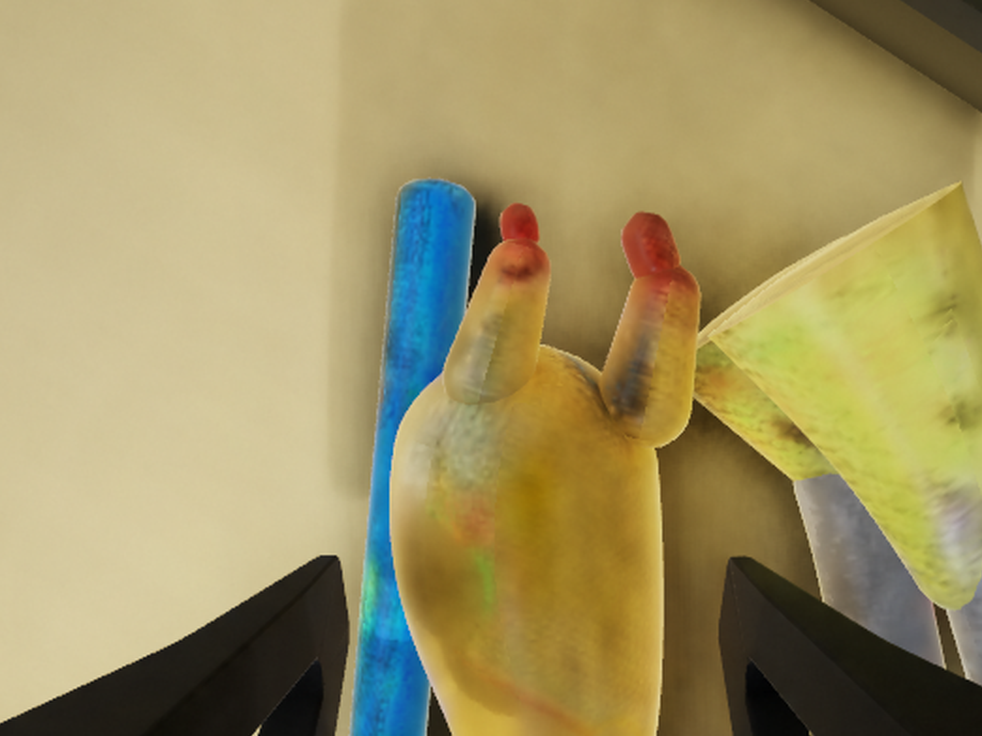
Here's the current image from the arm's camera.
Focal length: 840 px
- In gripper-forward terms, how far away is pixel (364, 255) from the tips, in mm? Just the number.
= 56
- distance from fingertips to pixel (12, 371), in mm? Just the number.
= 109
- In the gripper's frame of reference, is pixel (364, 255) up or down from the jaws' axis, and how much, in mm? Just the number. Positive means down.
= -31
